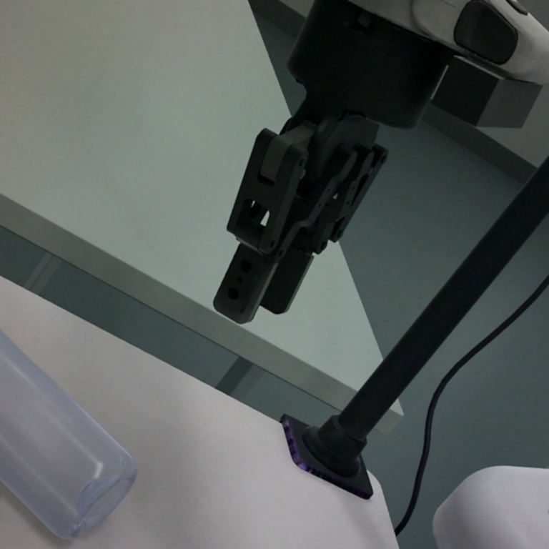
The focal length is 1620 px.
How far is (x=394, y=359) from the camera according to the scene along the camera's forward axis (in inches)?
48.11

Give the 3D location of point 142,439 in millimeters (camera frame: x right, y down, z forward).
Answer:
(-90, 113, 1106)

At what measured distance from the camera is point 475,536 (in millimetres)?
433

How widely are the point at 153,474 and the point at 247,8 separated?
4.756ft

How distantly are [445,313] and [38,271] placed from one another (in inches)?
59.41

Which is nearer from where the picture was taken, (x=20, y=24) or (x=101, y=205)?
(x=101, y=205)

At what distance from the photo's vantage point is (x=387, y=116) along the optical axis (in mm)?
801

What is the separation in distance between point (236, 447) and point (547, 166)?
30.4 centimetres

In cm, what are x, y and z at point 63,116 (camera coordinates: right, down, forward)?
(-20.0, -15.0, 153.1)

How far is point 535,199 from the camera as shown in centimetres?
116.9

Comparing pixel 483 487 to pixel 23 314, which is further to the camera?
pixel 23 314

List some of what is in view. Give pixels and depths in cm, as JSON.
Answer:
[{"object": "clear plastic bottle", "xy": [76, 461], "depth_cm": 91.6}]

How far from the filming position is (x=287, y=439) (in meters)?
1.247

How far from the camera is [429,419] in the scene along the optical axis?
4.077 feet

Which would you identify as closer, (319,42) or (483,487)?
(483,487)

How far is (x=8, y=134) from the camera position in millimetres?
1407

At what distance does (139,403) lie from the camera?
45.13 inches

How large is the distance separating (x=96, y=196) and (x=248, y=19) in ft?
3.285
